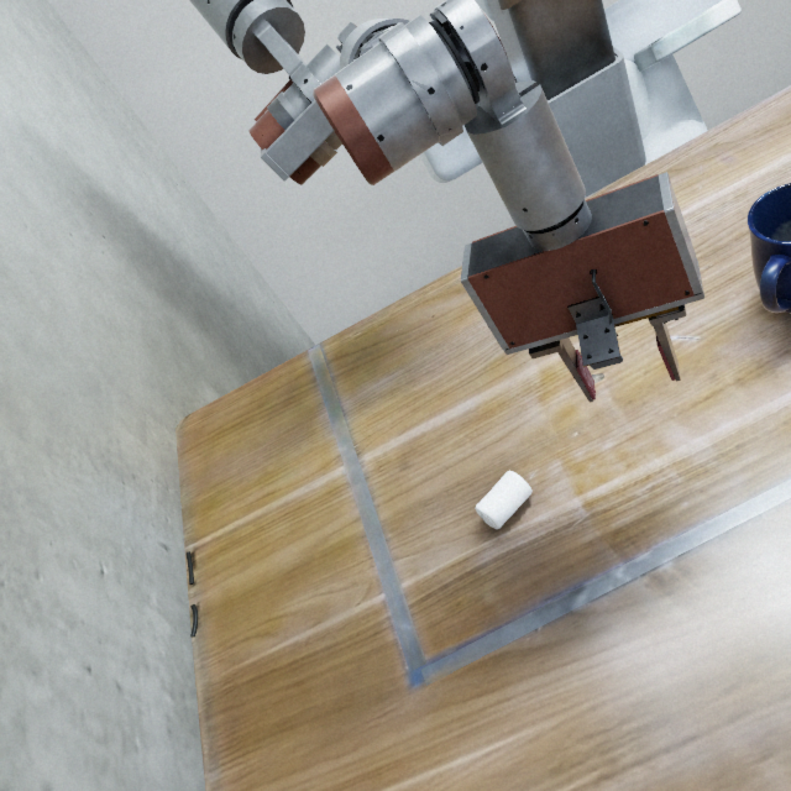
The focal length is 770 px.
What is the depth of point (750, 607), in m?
0.616
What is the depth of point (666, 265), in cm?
52.3
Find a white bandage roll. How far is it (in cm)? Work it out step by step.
Position in the image: (514, 494)
Endpoints: (484, 521), (522, 478)
Size in the image = √((522 - 484)² + (521 - 478)²) = 57 px
Real size ≈ 5.6 cm
Depth = focal length · real size / size in the image = 770 · 5.6 / 57 = 75.6 cm
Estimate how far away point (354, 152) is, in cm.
44.0
